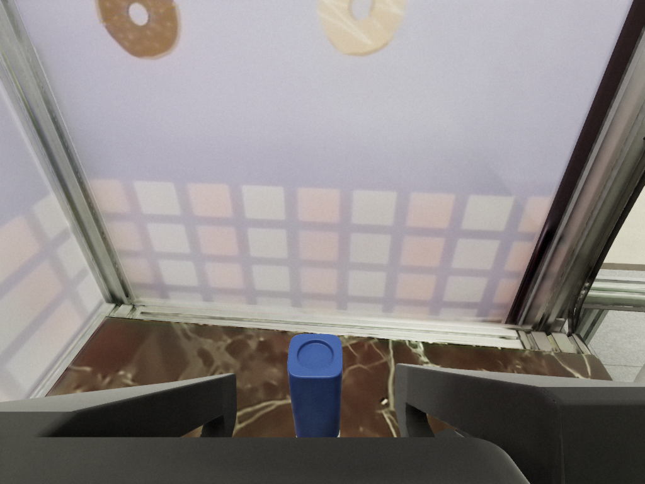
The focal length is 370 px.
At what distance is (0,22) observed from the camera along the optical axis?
0.386 metres

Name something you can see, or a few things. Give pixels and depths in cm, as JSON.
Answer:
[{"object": "blue marker cap", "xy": [318, 409], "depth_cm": 11.1}]

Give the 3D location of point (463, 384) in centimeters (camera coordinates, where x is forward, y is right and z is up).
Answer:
(6.5, 2.5, -2.5)

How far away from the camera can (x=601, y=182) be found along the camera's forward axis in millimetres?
448

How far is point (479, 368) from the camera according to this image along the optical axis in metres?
0.489

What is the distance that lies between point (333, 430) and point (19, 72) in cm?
51.2

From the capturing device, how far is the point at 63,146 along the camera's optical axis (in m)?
0.484

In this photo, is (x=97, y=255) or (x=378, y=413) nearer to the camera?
(x=378, y=413)

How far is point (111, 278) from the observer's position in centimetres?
58.7

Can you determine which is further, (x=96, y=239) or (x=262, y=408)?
(x=96, y=239)

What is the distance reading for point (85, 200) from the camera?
1.737ft

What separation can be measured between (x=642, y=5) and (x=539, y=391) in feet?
1.601

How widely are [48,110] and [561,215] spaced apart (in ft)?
2.179

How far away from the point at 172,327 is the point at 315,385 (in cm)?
50.1

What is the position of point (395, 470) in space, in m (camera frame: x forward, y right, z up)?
(0.036, 0.007, -0.022)

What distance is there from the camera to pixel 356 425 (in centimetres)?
42.7

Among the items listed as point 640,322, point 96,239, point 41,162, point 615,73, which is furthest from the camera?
point 640,322

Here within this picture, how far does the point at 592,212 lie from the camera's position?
0.481 meters
